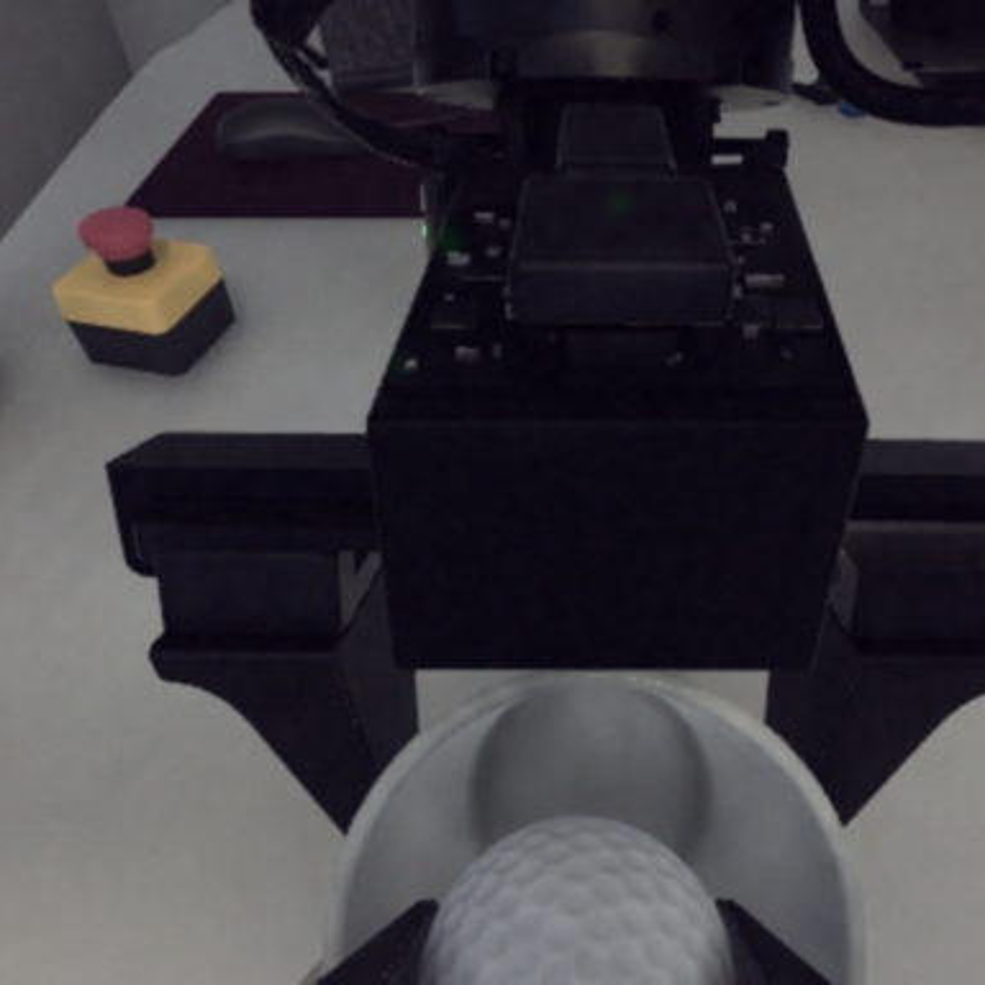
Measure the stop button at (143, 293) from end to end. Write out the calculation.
Real size: about 9.0 cm
Edge pixels: (103, 363), (175, 241)
Size in the image = sqrt((175 - 103)^2 + (363 - 241)^2) = 142 px
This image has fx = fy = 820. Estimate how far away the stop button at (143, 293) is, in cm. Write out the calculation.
Distance from the camera = focal length * real size / size in the image = 820 * 9.0 / 142 = 52.0 cm
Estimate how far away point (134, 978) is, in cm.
29.3
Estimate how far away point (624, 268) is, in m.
0.06
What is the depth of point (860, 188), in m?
0.72
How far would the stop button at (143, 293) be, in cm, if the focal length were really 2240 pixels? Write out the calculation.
Distance from the camera = focal length * real size / size in the image = 2240 * 9.0 / 142 = 142.0 cm
